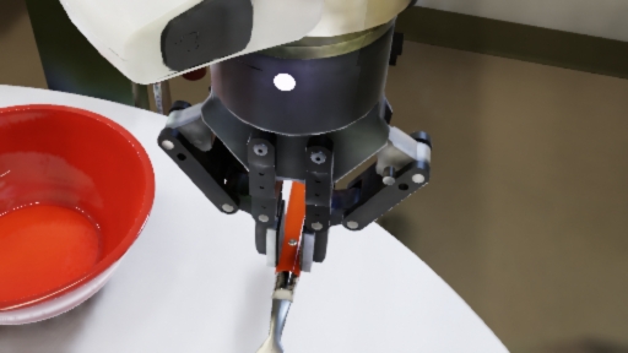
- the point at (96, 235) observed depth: 0.48 m.
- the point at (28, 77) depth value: 1.72 m.
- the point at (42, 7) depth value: 0.65 m.
